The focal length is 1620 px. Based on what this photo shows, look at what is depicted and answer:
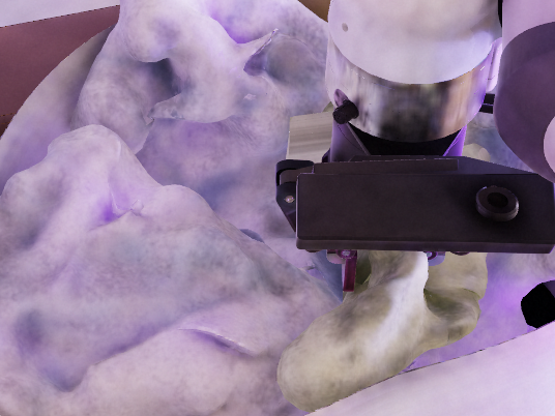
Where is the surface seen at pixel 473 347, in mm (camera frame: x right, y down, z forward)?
(129, 92, 1064)

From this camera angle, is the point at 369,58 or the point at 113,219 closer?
the point at 369,58

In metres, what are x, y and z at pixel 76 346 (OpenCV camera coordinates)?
(-0.125, 0.086, 1.009)

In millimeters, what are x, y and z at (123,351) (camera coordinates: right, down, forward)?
(-95, 89, 1002)

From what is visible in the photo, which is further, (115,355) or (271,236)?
(271,236)

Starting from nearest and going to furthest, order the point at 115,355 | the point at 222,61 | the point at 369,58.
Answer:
the point at 369,58 < the point at 115,355 < the point at 222,61

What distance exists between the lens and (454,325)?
0.988m

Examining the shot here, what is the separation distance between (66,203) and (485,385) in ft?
0.944

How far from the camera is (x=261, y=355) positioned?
0.992 metres

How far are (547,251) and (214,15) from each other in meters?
0.360

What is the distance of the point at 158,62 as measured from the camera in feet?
3.690

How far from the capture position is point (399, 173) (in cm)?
83.2

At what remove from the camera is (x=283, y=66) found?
1138mm

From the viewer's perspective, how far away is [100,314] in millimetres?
1002

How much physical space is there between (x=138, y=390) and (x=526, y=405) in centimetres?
24.2

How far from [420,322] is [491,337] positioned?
10.8 cm

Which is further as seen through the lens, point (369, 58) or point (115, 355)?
point (115, 355)

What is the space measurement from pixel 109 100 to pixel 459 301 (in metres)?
0.275

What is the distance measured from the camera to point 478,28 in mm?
808

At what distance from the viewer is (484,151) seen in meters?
1.090

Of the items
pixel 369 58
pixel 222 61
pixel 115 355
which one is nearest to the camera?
pixel 369 58

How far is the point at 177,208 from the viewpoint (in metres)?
1.039

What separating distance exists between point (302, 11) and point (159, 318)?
0.250m
